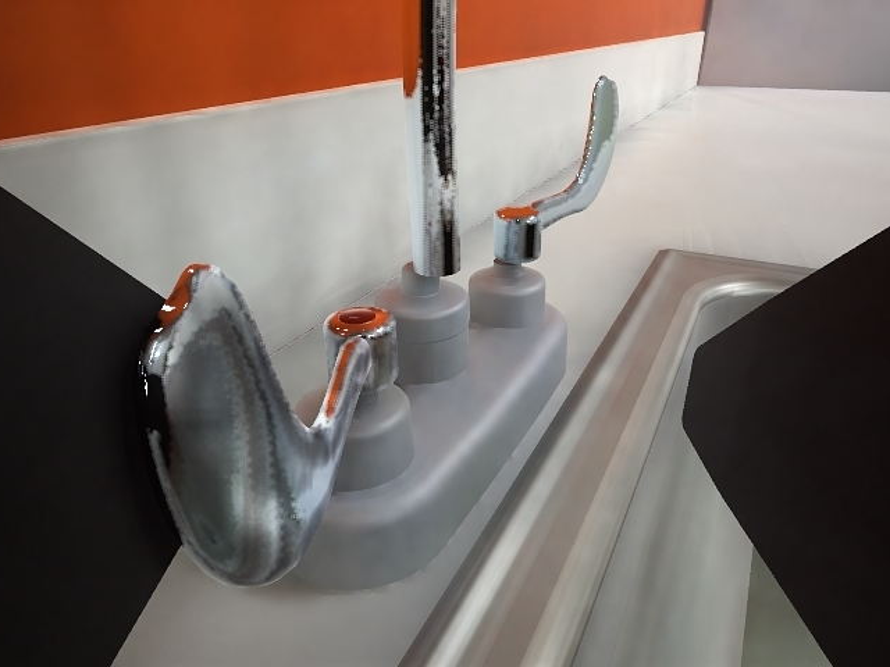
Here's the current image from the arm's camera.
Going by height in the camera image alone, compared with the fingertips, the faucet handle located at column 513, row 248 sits higher.
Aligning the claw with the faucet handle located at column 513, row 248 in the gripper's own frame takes 0.022 metres right and 0.035 metres down.
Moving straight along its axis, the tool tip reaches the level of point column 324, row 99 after 0.228 metres.
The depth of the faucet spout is 0.188 metres.
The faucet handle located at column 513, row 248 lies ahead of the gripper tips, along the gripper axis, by 0.155 metres.
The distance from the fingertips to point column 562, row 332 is 0.171 metres.
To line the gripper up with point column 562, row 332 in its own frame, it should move 0.042 metres right and 0.068 metres down.
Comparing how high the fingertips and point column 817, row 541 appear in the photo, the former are higher.
